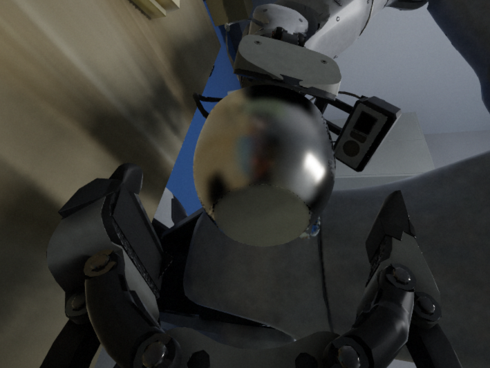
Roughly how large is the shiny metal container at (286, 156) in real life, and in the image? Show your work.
Real span ≈ 8.1 cm
Edges: (264, 85), (264, 246)
Apparent span = 246 − 85 = 161 px
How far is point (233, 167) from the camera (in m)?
0.100
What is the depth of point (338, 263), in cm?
26.5
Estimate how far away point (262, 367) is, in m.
0.058
